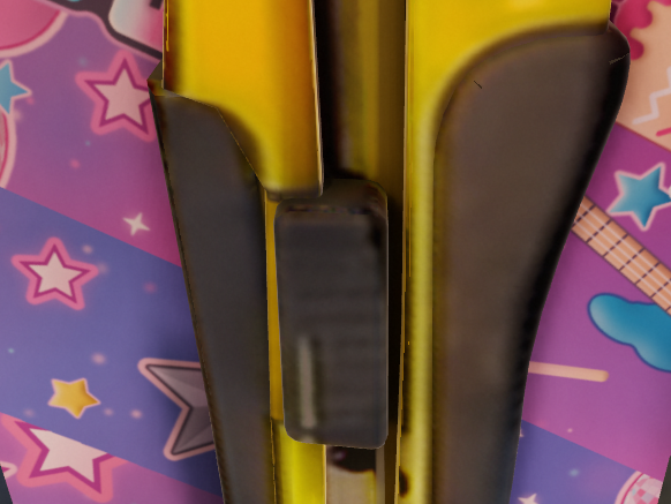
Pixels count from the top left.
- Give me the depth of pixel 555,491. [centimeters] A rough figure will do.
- 14 cm.
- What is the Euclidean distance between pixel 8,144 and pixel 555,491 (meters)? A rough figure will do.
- 0.09 m.
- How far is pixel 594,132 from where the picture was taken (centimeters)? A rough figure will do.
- 9 cm.
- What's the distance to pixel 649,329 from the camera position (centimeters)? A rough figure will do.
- 12 cm.
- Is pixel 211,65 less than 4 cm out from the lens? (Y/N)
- N.
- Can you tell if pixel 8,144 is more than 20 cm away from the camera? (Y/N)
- N.
